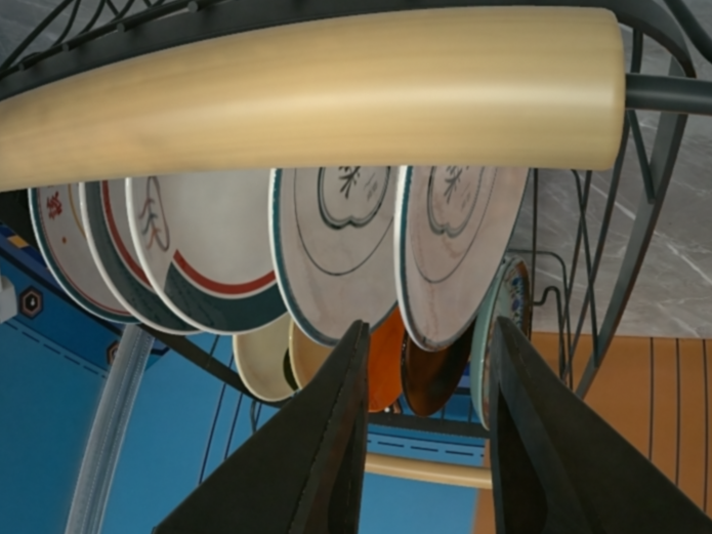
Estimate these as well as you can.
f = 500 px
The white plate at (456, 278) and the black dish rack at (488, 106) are 21cm apart.
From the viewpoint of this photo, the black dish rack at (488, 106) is 5cm away.
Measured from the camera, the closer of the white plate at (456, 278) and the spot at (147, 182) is the spot at (147, 182).
